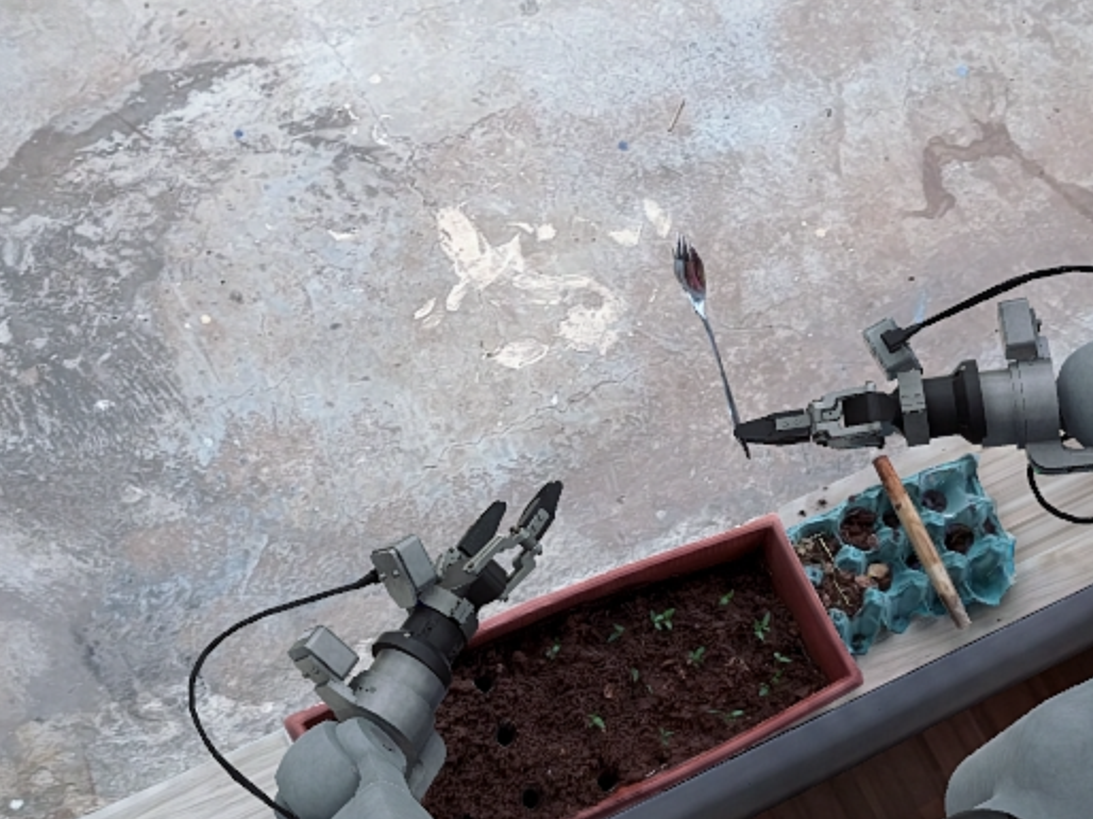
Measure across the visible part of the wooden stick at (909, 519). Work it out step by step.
Real size ~ 19.4 cm
Endpoints: (878, 456), (964, 629)
Size in the image = sqrt((964 - 878)**2 + (629 - 456)**2) = 193 px
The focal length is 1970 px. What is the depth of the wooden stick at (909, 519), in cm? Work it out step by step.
Distance = focal length * real size / size in the image = 1970 * 19.4 / 193 = 198.0 cm
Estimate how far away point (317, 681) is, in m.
1.516
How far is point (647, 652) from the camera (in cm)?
182.8
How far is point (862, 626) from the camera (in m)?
1.980
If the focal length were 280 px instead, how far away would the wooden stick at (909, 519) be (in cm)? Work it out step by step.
Distance = focal length * real size / size in the image = 280 * 19.4 / 193 = 28.1 cm
